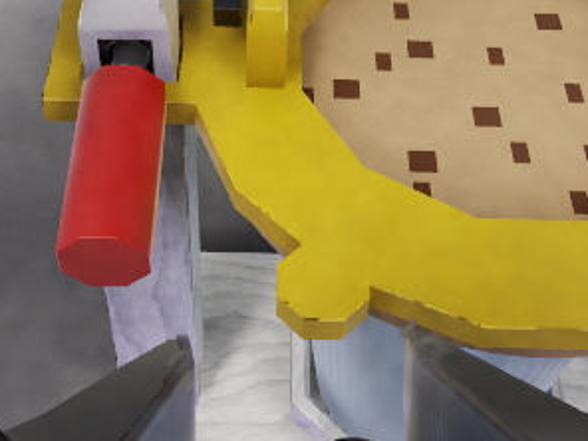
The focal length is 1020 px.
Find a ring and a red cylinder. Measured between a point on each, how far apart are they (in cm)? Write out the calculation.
Ring: at (557, 293), depth ≈ 15.5 cm
Red cylinder: at (94, 207), depth ≈ 15.4 cm
Difference in the image plane ≈ 7.1 cm
Depth difference = 15.5 - 15.4 = 0.1 cm
Distance = √(difference in the image plane² + depth difference²) = √(7.1² + 0.1²) = 7.1 cm
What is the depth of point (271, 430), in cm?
26.5
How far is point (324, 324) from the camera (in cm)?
15.2
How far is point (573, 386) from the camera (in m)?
0.275
